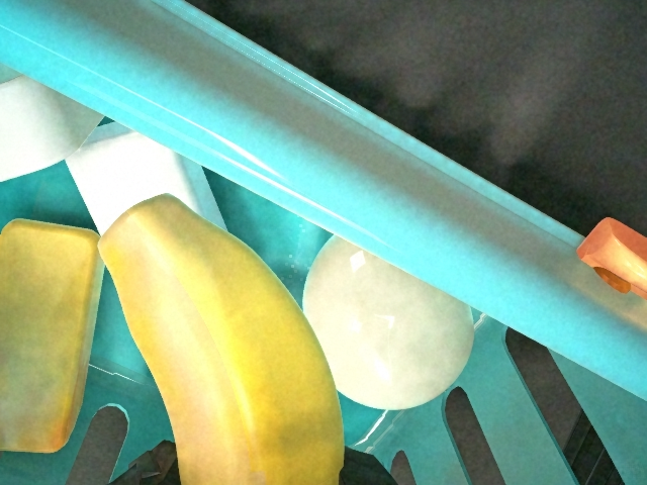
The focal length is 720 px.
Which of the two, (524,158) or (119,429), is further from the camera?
(119,429)

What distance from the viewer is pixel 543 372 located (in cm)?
25.4

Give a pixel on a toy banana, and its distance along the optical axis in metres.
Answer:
(229, 358), 0.112 metres

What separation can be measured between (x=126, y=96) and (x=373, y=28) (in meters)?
0.142

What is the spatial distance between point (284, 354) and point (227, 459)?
19mm

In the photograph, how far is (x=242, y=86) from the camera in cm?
7.3

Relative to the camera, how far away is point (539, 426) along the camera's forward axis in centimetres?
20.1

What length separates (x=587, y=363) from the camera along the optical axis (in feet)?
0.269

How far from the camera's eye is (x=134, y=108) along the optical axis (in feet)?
0.218

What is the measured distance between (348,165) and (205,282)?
4.8cm

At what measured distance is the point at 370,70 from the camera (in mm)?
202

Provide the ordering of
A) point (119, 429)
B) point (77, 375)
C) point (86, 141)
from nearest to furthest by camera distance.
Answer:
point (86, 141) → point (77, 375) → point (119, 429)

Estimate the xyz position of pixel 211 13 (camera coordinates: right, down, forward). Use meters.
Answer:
(-0.030, -0.062, 0.194)

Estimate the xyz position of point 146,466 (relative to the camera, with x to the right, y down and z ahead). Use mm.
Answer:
(-31, 39, 127)

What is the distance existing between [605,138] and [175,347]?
0.501 ft

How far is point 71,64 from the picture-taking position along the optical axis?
6.4cm

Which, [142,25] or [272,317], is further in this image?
[272,317]

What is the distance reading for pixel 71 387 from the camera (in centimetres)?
20.9
